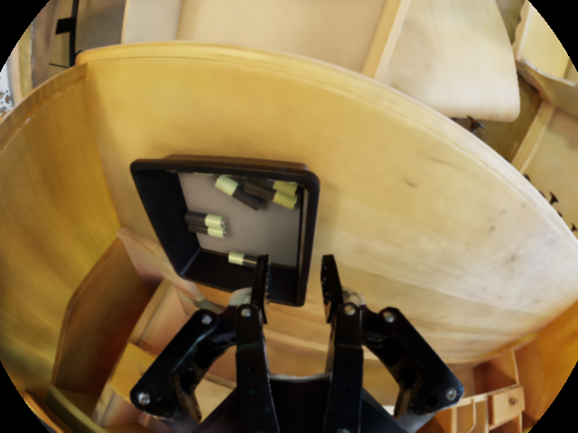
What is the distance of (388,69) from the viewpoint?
376 millimetres

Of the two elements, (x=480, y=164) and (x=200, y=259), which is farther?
(x=200, y=259)

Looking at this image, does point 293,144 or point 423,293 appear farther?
point 423,293

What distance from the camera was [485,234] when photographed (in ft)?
0.61

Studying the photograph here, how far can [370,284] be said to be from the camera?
272 millimetres

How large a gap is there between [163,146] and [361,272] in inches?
10.76

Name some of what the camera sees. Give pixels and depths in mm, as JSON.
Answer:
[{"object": "battery", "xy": [219, 222], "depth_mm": 233}]

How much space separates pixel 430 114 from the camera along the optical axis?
0.448ft

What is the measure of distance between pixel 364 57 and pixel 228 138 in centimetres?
22.5

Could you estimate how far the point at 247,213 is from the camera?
0.764 ft

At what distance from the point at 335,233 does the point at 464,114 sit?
462 millimetres

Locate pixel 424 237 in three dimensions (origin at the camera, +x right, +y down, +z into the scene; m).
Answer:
(0.146, 0.023, 0.207)

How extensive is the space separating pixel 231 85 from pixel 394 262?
248 millimetres

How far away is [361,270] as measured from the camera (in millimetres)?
257

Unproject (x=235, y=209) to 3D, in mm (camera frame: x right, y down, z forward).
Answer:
(-57, -7, 233)

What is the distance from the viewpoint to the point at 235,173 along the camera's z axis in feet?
0.49

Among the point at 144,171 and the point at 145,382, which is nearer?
the point at 145,382

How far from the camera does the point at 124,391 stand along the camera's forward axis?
7.07 inches
